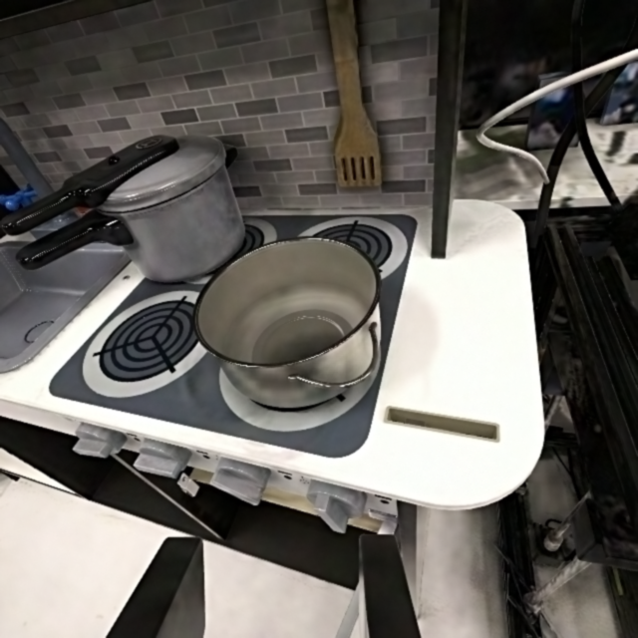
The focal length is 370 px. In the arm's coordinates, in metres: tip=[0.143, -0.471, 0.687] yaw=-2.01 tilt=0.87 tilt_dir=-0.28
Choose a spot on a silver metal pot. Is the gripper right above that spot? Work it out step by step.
Silver metal pot: at (290, 344)
Spot straight below the gripper: below the image
Error right in the image ~ -0.035 m
Error up in the image ~ 0.166 m
Image right, in the arm's axes = (cos(yaw), sin(yaw)) = (cos(-2.01), sin(-2.01)) = (-0.425, -0.905)
Image up, in the arm's axes = (-sin(yaw), cos(yaw)) = (0.905, -0.425)
Move = error right * image right + error up * image up = -0.035 * (-0.425, -0.905) + 0.166 * (0.905, -0.425) = (0.165, -0.039) m
Target = tip + move = (0.143, -0.471) + (0.165, -0.039) = (0.308, -0.510) m
Distance to move = sqrt(0.165**2 + (-0.039)**2) = 0.170 m
Lined up (within 0.02 m)? 0.170 >= 0.02, so no
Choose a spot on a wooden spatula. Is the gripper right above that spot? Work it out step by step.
Wooden spatula: at (341, 19)
Spot straight below the gripper: below the image
Error right in the image ~ 0.034 m
Error up in the image ~ 0.342 m
Image right, in the arm's axes = (cos(yaw), sin(yaw)) = (cos(-2.01), sin(-2.01)) = (-0.425, -0.905)
Image up, in the arm's axes = (-sin(yaw), cos(yaw)) = (0.905, -0.425)
Move = error right * image right + error up * image up = 0.034 * (-0.425, -0.905) + 0.342 * (0.905, -0.425) = (0.295, -0.176) m
Target = tip + move = (0.143, -0.471) + (0.295, -0.176) = (0.438, -0.647) m
Distance to move = sqrt(0.295**2 + (-0.176)**2) = 0.344 m
Lined up (within 0.02 m)? 0.344 >= 0.02, so no
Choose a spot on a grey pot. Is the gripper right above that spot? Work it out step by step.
Grey pot: at (198, 234)
Spot straight below the gripper: below the image
Error right in the image ~ -0.115 m
Error up in the image ~ 0.273 m
Image right, in the arm's axes = (cos(yaw), sin(yaw)) = (cos(-2.01), sin(-2.01)) = (-0.425, -0.905)
Image up, in the arm's axes = (-sin(yaw), cos(yaw)) = (0.905, -0.425)
Move = error right * image right + error up * image up = -0.115 * (-0.425, -0.905) + 0.273 * (0.905, -0.425) = (0.296, -0.012) m
Target = tip + move = (0.143, -0.471) + (0.296, -0.012) = (0.439, -0.483) m
Distance to move = sqrt(0.296**2 + (-0.012)**2) = 0.296 m
Lined up (within 0.02 m)? 0.296 >= 0.02, so no
